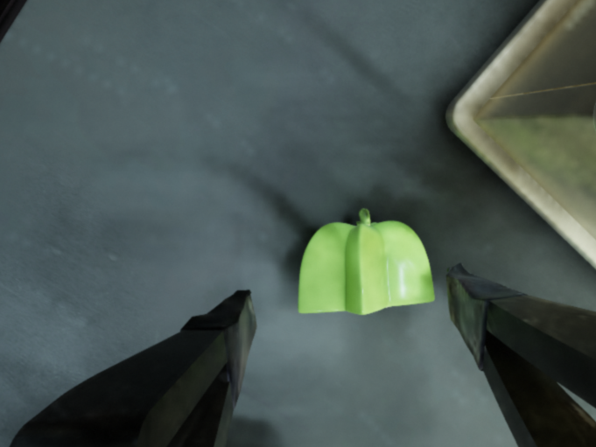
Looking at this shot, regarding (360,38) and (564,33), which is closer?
(564,33)

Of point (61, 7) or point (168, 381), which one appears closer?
point (168, 381)

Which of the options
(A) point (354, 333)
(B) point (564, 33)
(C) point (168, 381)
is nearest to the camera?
(C) point (168, 381)

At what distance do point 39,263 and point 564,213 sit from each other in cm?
20.5

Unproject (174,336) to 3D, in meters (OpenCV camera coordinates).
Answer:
(-0.031, 0.029, 0.122)

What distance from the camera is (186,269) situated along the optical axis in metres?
0.192

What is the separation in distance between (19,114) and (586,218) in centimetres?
20.7

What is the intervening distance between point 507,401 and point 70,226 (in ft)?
0.544

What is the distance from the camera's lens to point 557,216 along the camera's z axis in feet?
0.560

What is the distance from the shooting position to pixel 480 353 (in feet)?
0.419

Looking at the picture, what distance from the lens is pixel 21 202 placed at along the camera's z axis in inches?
7.42

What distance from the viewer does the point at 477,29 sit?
0.169 meters

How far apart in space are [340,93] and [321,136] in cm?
1.8

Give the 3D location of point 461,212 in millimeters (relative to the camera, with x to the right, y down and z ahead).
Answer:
(67, -5, 183)

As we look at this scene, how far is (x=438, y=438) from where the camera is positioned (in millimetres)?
205

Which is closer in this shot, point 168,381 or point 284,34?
point 168,381

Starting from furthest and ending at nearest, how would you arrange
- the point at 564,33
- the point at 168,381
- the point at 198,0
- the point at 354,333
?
the point at 354,333, the point at 198,0, the point at 564,33, the point at 168,381

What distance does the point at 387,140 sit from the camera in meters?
0.178

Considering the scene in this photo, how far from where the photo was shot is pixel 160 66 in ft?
0.578

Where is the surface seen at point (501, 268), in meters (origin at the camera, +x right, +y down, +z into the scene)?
(0.086, 0.019, 0.188)

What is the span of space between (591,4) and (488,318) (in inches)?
4.12

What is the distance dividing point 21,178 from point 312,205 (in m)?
0.108

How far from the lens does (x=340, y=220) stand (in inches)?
7.31
